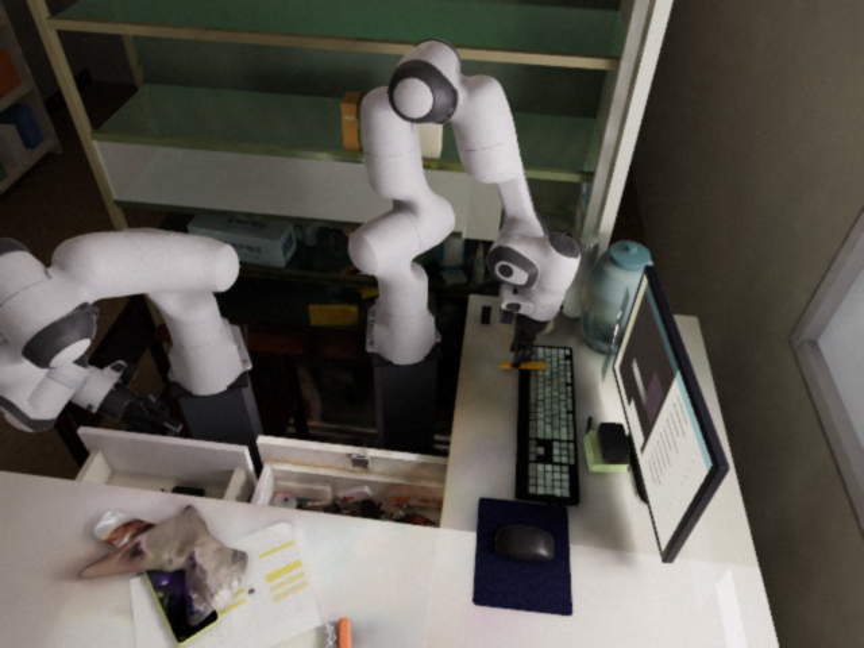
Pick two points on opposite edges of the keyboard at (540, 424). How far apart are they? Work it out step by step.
Actual size ≈ 12.8 cm
Opposite edges: (517, 424), (576, 426)
Size in pixels = sqrt((576 - 517)^2 + (426 - 424)^2) = 59 px
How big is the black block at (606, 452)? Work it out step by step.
Actual size ≈ 10.1 cm
Opposite edges: (606, 422), (606, 472)
Size in pixels = 472 - 422 = 50 px
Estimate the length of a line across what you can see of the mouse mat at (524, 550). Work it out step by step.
Actual size ≈ 21.1 cm
Opposite edges: (521, 610), (528, 502)
Size in pixels = sqrt((528 - 521)^2 + (610 - 502)^2) = 108 px
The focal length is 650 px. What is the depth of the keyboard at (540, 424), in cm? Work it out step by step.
Depth = focal length * actual size / size in pixels = 650 * 12.8 / 59 = 141.0 cm
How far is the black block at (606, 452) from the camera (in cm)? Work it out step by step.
Depth = focal length * actual size / size in pixels = 650 * 10.1 / 50 = 131.3 cm
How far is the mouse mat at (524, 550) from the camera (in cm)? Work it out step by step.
Depth = focal length * actual size / size in pixels = 650 * 21.1 / 108 = 127.0 cm
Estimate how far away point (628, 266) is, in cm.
141.0
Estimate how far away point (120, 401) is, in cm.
142.1
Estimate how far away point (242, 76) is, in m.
1.84
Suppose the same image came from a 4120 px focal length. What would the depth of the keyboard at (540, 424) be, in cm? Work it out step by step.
Depth = focal length * actual size / size in pixels = 4120 * 12.8 / 59 = 893.8 cm
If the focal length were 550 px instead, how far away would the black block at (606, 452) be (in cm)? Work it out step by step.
Depth = focal length * actual size / size in pixels = 550 * 10.1 / 50 = 111.1 cm
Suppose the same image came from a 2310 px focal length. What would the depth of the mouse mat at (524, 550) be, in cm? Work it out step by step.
Depth = focal length * actual size / size in pixels = 2310 * 21.1 / 108 = 451.3 cm
